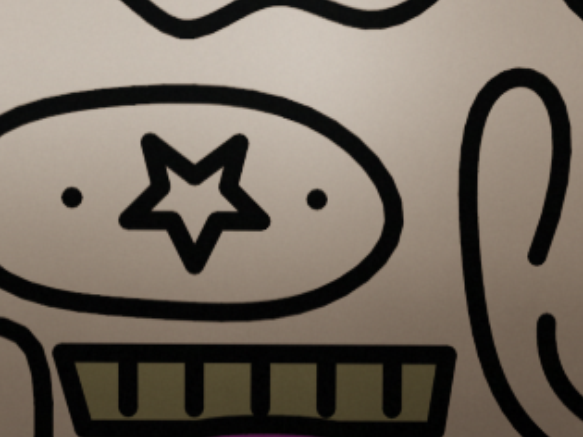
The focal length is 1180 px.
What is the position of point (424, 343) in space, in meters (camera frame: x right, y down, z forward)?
(0.012, 0.011, 0.106)

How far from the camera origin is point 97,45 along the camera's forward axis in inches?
4.17

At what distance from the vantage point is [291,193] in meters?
0.106

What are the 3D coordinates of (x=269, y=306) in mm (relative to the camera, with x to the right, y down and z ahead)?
(-2, 8, 106)

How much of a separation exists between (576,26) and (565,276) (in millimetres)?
22

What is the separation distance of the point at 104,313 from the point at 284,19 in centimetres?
3.1

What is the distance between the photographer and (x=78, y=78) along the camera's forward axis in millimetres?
106

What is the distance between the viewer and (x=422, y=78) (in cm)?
10.6

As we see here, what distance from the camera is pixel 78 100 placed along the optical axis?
0.348ft

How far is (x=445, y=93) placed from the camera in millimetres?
106

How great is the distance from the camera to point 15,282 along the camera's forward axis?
0.106 meters

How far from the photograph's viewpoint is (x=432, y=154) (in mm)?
106

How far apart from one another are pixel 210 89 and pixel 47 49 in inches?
0.59

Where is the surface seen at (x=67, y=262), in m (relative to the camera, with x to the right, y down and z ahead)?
(-0.020, 0.004, 0.106)

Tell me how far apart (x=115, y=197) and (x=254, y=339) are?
0.018 metres

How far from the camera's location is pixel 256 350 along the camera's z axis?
0.106 meters

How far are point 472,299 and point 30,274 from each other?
0.040 meters
